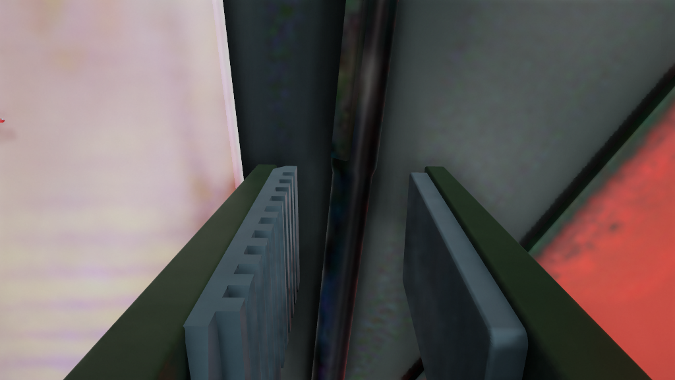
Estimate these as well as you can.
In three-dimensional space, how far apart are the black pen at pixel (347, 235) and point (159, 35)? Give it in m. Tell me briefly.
Best guess: 0.051 metres.

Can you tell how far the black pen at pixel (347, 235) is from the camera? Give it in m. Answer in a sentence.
The depth is 0.086 metres.

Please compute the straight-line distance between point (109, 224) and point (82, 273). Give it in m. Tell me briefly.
Estimated: 0.014 metres.

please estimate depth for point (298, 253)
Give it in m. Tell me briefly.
Somewhere near 0.081 metres.

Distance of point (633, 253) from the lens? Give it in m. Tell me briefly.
Approximately 0.093 metres.

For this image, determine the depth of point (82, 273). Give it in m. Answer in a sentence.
It's roughly 0.091 metres from the lens.

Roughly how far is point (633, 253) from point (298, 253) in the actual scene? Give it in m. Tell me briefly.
Looks like 0.074 metres.

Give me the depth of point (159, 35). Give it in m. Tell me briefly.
0.075 metres from the camera.

